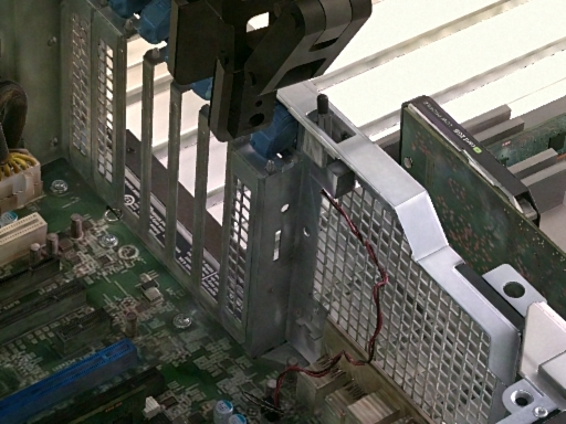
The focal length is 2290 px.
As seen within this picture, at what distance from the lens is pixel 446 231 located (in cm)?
103.8

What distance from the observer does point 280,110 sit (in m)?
0.921

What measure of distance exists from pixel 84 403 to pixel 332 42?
28.3 cm

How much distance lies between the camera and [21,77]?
102.4 cm

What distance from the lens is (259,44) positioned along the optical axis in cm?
73.8

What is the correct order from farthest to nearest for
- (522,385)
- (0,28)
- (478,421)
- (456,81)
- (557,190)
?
(456,81) > (557,190) > (0,28) > (478,421) > (522,385)

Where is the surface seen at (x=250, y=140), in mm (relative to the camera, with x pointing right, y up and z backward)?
(-13, 29, -924)

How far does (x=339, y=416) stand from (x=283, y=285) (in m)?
0.064

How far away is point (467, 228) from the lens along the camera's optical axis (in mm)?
1020

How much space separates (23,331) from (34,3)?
5.64 inches

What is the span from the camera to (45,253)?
102.9 cm

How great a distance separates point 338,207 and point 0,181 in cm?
19.3

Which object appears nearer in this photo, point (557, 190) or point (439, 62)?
point (557, 190)

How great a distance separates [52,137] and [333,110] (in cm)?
21.6

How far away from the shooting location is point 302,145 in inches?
36.39

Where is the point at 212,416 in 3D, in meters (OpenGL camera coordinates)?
(-0.030, -0.087, -0.970)

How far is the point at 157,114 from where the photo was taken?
1.133 metres

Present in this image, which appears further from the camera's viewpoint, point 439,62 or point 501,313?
point 439,62

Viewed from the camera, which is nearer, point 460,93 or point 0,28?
point 0,28

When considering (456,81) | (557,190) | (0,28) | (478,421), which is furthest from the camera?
(456,81)

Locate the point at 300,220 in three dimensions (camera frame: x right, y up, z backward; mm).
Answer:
(7, -3, -952)

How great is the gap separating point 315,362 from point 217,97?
218 mm

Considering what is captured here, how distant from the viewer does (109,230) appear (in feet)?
3.418
